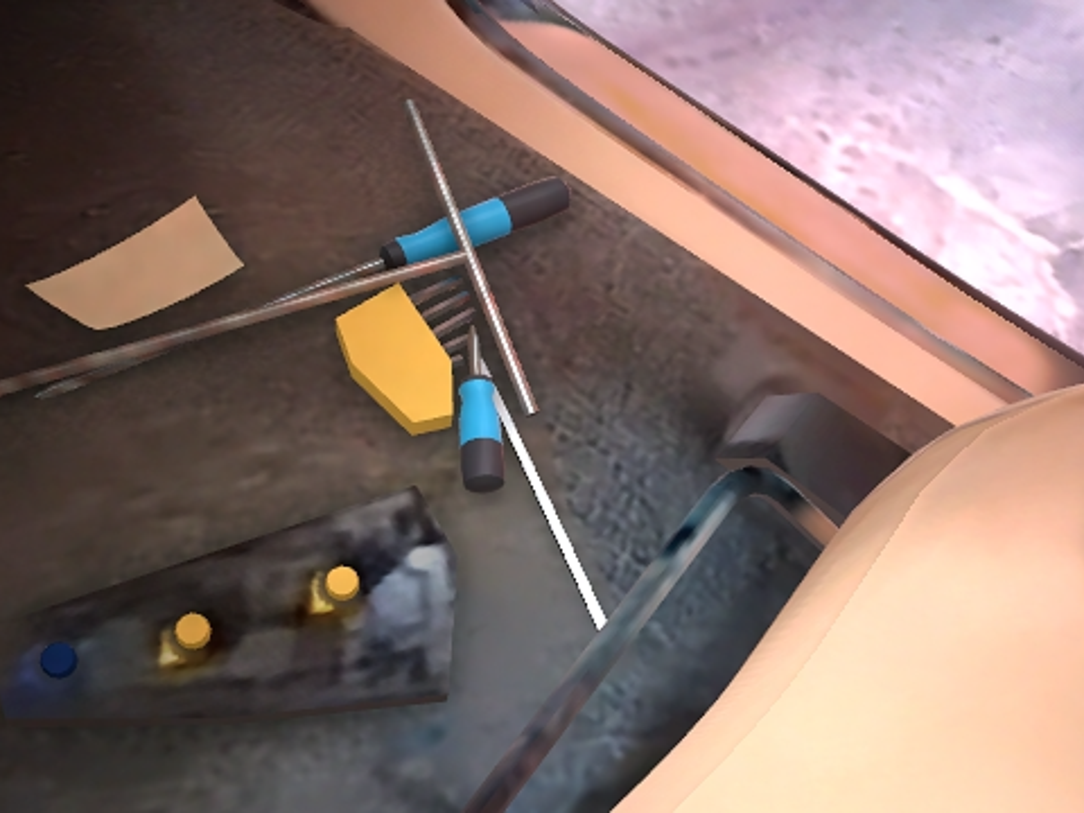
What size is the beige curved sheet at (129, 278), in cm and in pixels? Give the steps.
Actual size ~ 8.6 cm
Endpoints: (65, 312), (218, 232)
Apparent size = sqrt((218 - 65)**2 + (312 - 232)**2) = 173 px
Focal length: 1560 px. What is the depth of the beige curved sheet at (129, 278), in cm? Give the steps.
Depth = focal length * actual size / apparent size = 1560 * 8.6 / 173 = 77.5 cm
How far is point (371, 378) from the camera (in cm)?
74.7
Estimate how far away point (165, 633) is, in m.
0.669
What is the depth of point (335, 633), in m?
0.684
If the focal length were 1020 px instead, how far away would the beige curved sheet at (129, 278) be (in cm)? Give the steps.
Depth = focal length * actual size / apparent size = 1020 * 8.6 / 173 = 50.7 cm
